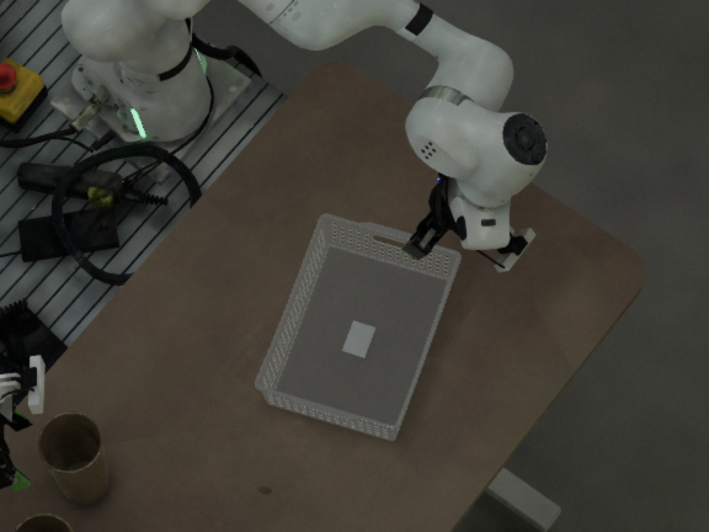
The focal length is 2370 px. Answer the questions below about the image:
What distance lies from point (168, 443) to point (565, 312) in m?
0.597

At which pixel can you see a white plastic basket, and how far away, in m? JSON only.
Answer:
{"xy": [382, 320], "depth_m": 3.393}

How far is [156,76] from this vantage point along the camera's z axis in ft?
11.495

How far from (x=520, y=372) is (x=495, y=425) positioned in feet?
0.288

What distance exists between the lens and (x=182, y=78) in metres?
3.547

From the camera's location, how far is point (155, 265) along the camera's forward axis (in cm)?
344.2

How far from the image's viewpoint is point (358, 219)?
3465mm

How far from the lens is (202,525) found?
327.3cm

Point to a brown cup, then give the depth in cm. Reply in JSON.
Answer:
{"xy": [72, 456], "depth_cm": 328.9}

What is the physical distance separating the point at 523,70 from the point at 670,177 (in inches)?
14.09

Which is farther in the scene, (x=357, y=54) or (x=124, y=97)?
(x=357, y=54)

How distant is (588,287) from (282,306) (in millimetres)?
441

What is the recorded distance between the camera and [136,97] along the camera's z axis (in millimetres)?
3578

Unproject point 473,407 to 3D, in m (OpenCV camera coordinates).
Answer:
(0.167, 0.198, 3.337)

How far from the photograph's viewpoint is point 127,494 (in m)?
3.295

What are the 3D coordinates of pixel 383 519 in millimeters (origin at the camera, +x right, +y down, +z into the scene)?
(40, 349, 3271)

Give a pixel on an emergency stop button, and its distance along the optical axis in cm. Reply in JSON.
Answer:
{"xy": [10, 94], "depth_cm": 366.3}

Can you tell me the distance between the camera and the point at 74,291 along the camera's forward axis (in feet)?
11.793

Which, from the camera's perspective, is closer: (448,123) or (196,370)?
(448,123)

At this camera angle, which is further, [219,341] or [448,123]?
[219,341]
